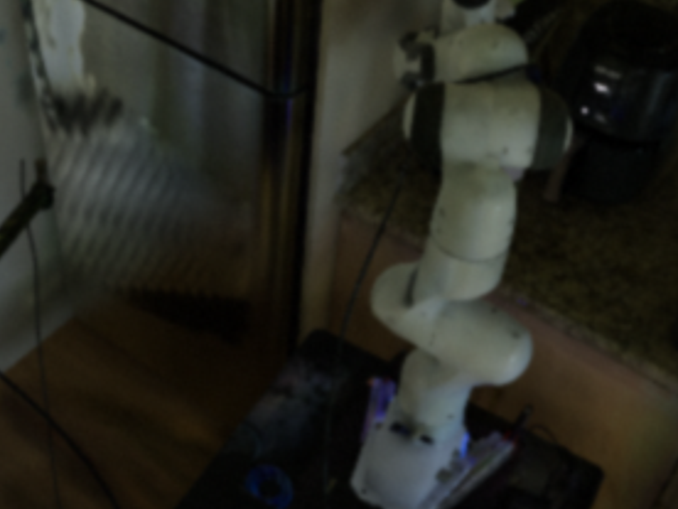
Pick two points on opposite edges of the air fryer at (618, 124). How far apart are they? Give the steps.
Physical span ≈ 41.0 cm
Edge pixels: (602, 206), (643, 2)
Span in pixels = √((643 − 602)² + (206 − 2)²) = 208 px
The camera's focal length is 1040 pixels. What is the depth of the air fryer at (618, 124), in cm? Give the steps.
Depth = focal length × physical span ÷ span in pixels = 1040 × 41.0 ÷ 208 = 205.0 cm
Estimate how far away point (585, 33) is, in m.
2.030
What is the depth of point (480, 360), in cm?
150.2
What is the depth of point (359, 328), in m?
2.455
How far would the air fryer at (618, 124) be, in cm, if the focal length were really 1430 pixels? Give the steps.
Depth = focal length × physical span ÷ span in pixels = 1430 × 41.0 ÷ 208 = 281.9 cm
